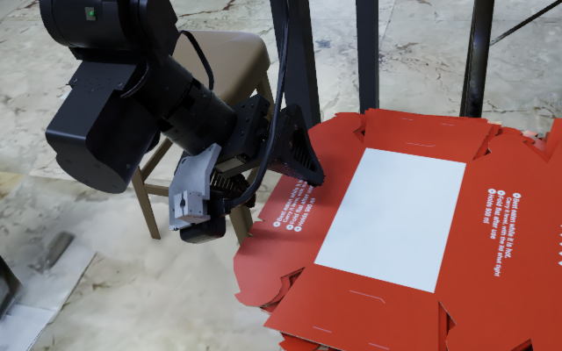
Camera-to-point (54,89) range, in cm? Answer: It's roughly 197.3 cm from the lens.
So which is further, the flattened box at (443,319) or point (524,18)? Answer: I think point (524,18).
Taking 70 cm as the threshold, is point (444,271) beyond it from the camera? Answer: No
